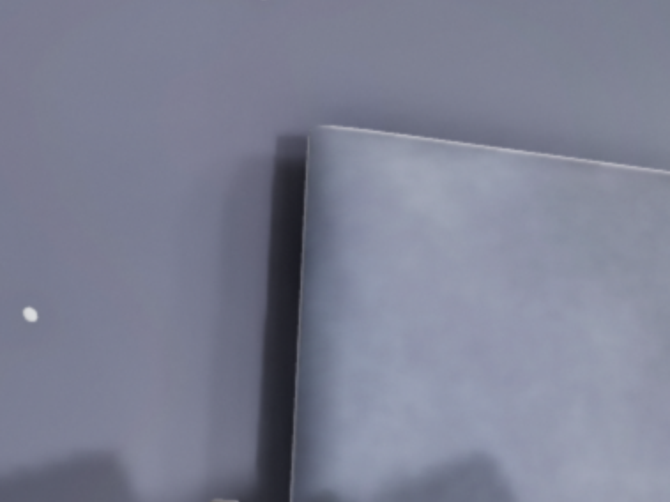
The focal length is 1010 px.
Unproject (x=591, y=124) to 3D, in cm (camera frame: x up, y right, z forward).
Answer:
(2.2, 4.4, 16.9)

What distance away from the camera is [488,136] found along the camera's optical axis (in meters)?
0.163

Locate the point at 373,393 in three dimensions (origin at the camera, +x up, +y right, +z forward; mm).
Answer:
(-18, 5, 130)

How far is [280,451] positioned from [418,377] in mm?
24

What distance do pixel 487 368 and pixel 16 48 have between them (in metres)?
0.080

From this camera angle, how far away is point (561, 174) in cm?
14.6

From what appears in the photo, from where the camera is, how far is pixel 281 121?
156 mm

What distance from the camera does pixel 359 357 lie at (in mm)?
131

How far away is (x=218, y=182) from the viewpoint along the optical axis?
0.151m

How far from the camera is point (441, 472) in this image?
12.9cm

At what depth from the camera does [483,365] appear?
5.28 inches

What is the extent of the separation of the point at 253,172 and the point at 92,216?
0.023 metres

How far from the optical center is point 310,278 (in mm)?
138

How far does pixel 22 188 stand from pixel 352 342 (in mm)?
50

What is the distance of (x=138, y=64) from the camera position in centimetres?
15.3

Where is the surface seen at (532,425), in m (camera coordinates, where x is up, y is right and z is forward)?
(-0.023, 0.027, 0.133)
